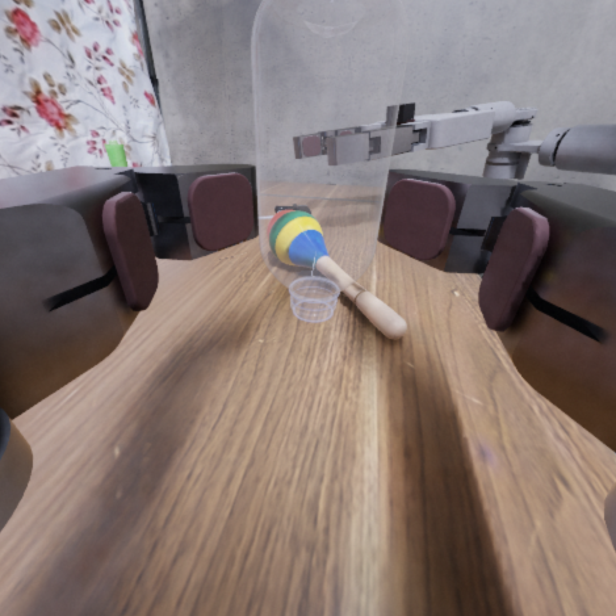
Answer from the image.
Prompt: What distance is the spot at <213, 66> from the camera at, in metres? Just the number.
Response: 0.674

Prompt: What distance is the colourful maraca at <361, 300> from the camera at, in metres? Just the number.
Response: 0.208

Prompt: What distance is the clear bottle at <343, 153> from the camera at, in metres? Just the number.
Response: 0.088

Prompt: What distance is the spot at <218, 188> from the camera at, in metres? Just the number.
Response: 0.098

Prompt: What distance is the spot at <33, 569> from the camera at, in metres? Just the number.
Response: 0.100

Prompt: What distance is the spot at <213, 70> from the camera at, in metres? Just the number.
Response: 0.679

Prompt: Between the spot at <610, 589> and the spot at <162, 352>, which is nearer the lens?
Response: spot at <610, 589>

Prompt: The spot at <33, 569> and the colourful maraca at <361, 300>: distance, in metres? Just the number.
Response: 0.196

